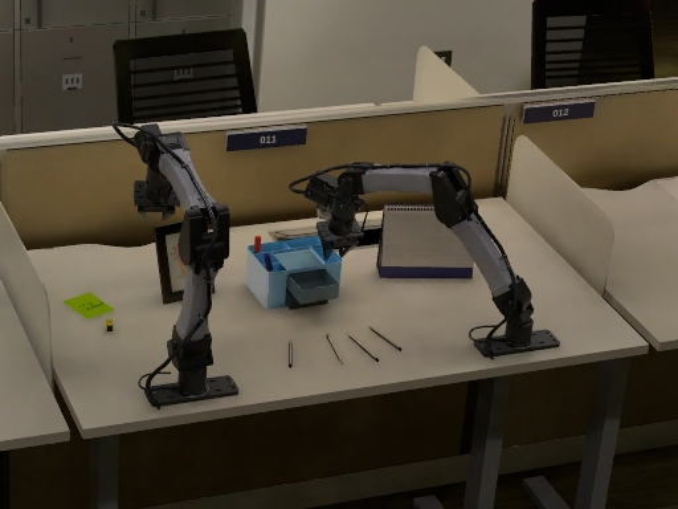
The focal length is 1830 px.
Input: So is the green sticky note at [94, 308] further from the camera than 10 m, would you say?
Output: no
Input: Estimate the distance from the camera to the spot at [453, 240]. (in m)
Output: About 4.53 m.
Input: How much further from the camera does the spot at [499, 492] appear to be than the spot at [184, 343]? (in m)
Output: The gap is 1.54 m.
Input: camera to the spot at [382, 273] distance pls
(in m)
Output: About 4.54 m from the camera.
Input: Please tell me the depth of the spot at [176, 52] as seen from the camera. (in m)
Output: Somewhere near 5.52 m.
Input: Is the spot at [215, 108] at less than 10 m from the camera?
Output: yes
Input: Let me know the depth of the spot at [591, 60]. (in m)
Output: Roughly 6.13 m from the viewpoint.
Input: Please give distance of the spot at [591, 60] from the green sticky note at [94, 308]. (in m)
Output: About 2.44 m, straight-line.
